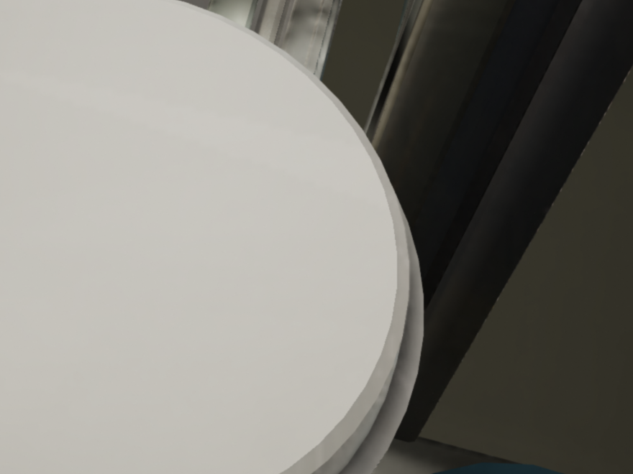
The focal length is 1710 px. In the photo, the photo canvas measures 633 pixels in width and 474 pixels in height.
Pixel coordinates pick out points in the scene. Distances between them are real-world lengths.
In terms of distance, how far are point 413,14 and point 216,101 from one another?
0.081 metres

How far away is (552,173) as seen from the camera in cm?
34.7

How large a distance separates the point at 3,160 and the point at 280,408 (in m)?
0.060

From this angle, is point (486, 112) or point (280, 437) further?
point (486, 112)

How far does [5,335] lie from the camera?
0.258 metres

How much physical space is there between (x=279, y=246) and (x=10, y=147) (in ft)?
0.150

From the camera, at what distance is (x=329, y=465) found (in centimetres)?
26.4

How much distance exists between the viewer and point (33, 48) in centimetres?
28.5

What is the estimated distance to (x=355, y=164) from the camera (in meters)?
0.287

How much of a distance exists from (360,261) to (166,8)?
0.057 meters

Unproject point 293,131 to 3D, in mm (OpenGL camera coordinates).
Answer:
(-4, 18, -287)

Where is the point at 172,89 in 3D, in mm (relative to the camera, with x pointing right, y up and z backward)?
(-24, 25, -286)

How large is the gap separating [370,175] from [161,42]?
0.042 m

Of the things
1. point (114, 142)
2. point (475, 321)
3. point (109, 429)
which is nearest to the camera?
point (109, 429)

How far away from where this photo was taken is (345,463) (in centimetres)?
27.3

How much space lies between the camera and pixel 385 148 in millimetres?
352

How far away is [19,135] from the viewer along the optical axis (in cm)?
27.6

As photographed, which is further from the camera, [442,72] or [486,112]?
[486,112]

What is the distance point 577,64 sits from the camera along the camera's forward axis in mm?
316

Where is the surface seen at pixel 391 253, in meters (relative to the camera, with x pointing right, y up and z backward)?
(0.012, -0.003, -0.280)

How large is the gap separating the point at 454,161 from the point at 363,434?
112 mm

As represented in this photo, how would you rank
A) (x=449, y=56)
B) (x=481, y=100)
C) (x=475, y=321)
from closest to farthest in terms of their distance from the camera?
1. (x=449, y=56)
2. (x=481, y=100)
3. (x=475, y=321)
